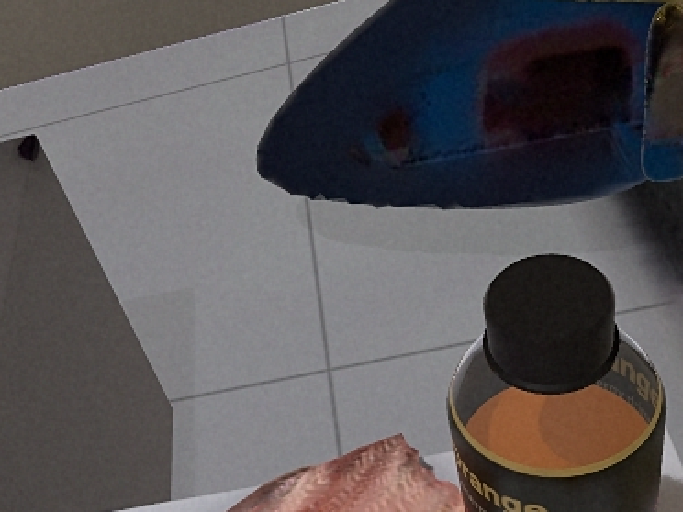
What's the camera's distance to the orange drink bottle @ (570, 456), in centimetres?
Answer: Around 25.0 cm
does pixel (537, 492) sit further than 10 cm away from the lens
Write 1 for yes and 0 for no.
Answer: 1
Judging by depth only, is pixel (202, 501) nearer to the viewer than pixel (582, 283)? Write 1 for yes and 0 for no.
Answer: 0
For my depth test, please say which of pixel (669, 443) and pixel (527, 322) is the farther object.
Answer: Pixel (669, 443)
Pixel (610, 490) — depth, in centimetres?
Answer: Around 25.8 cm
what depth is pixel (393, 511) at
[centimetres]
Answer: Around 37.1 cm
what's the real distance pixel (537, 492) to the orange drink bottle @ (570, 456)
[centimetres]
Answer: Around 1.5 cm
